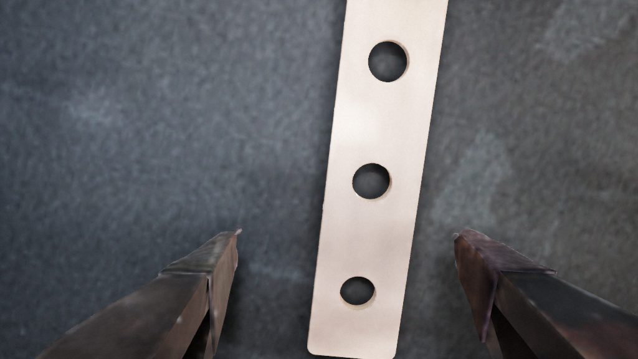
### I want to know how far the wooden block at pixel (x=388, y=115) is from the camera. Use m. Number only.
0.163

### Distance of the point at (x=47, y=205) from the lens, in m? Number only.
0.173

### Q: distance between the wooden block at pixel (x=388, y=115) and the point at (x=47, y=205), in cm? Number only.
11.0

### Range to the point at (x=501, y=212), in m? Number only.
0.174

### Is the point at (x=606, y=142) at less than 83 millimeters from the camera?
No

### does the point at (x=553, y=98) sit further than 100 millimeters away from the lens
Yes

